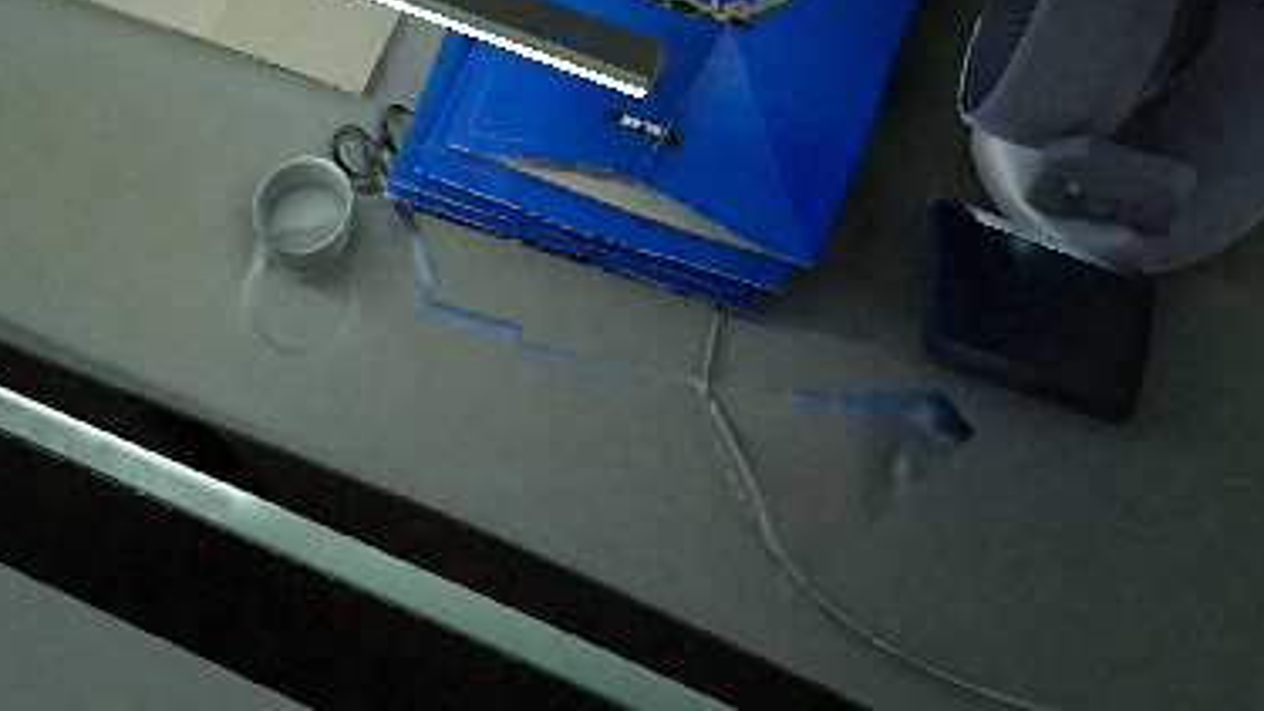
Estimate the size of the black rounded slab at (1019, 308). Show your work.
True size ≈ 16.2 cm
Endpoints: (923, 276), (1149, 352)
Apparent size = √((1149 − 923)² + (352 − 276)²) = 238 px
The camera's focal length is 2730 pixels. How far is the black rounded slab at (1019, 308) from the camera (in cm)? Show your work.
Distance from the camera = focal length × true size / apparent size = 2730 × 16.2 / 238 = 185.8 cm
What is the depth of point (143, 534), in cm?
281.4
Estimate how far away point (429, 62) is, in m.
2.138
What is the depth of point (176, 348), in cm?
208.4
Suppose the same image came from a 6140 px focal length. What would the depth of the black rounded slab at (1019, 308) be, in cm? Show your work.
Distance from the camera = focal length × true size / apparent size = 6140 × 16.2 / 238 = 417.9 cm
